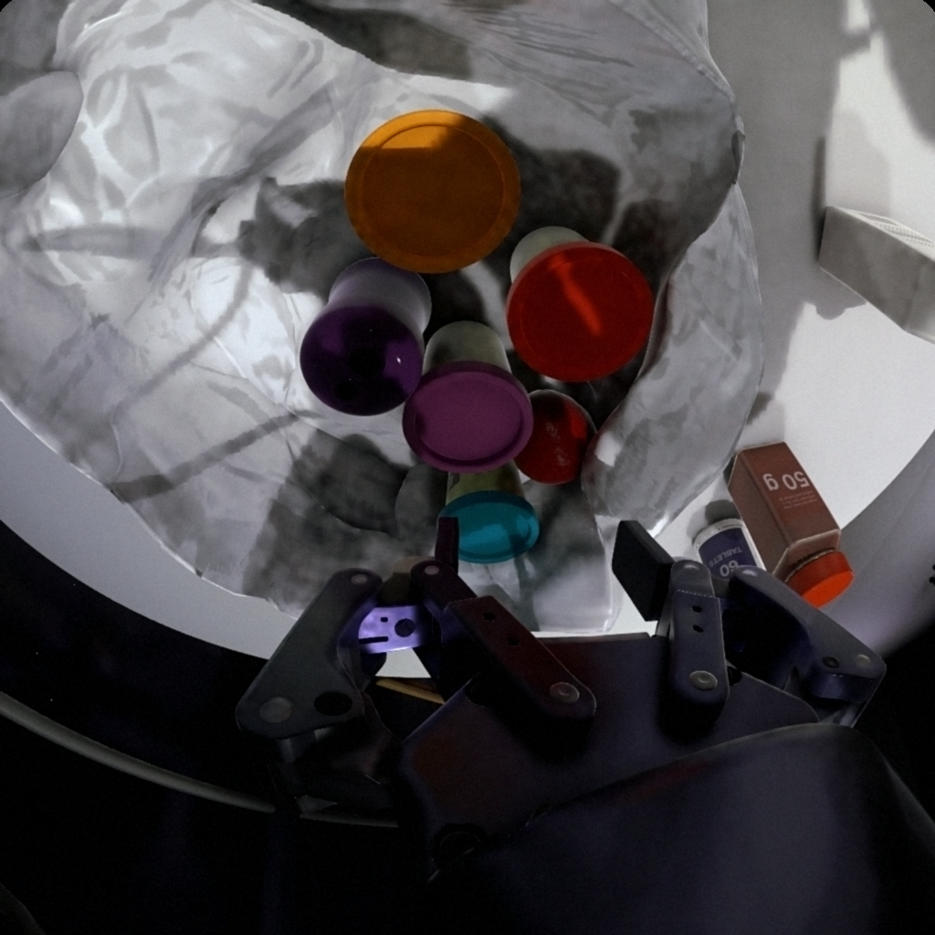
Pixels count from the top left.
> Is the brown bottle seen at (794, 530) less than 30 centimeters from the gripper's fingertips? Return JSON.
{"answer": true}
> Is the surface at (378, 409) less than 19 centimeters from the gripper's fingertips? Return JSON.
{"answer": true}
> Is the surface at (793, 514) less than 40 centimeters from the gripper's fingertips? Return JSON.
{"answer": true}
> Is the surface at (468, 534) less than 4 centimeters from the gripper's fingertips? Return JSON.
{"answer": false}
